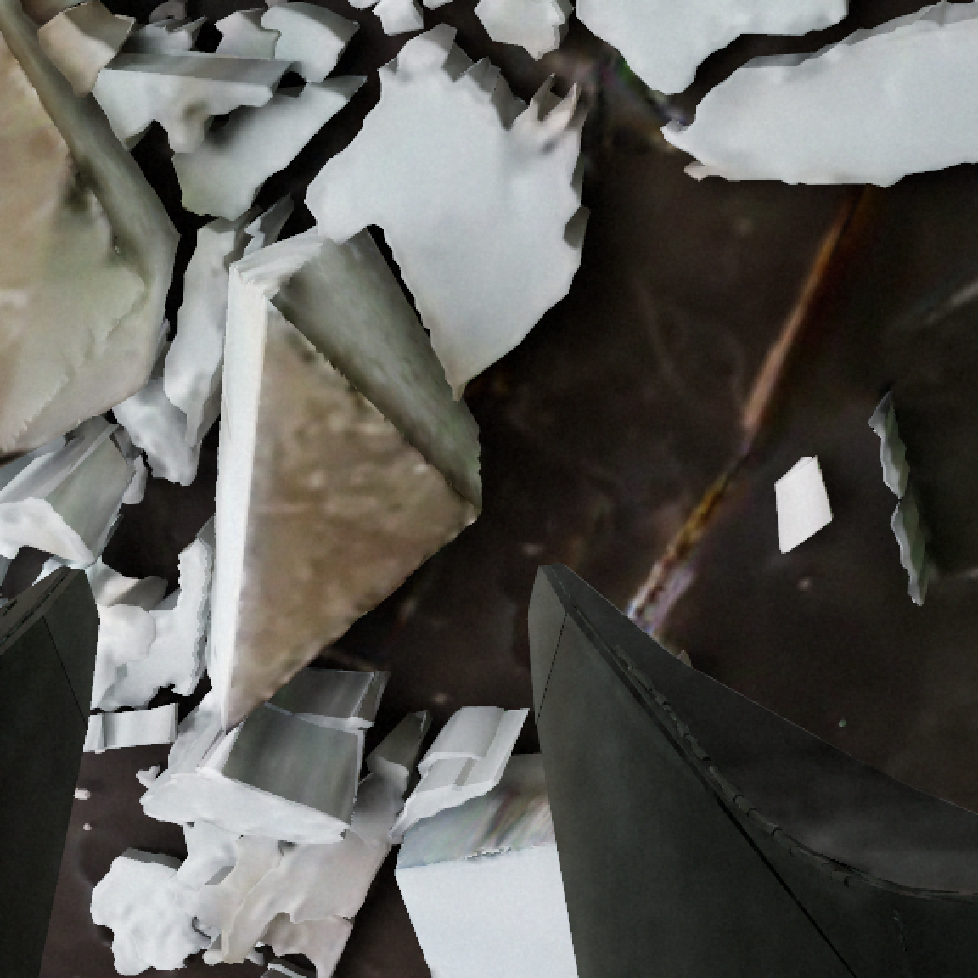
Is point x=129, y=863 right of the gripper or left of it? Left!
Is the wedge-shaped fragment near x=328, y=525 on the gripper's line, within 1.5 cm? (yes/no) No
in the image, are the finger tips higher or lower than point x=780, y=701 The finger tips are higher in the image.
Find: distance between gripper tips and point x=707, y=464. About 9.9 cm.
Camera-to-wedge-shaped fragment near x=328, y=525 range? About 18.4 cm from the camera.
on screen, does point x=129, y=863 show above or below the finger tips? Point x=129, y=863 appears below the finger tips in the photo.
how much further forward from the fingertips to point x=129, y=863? Point x=129, y=863 is 0.8 cm ahead.
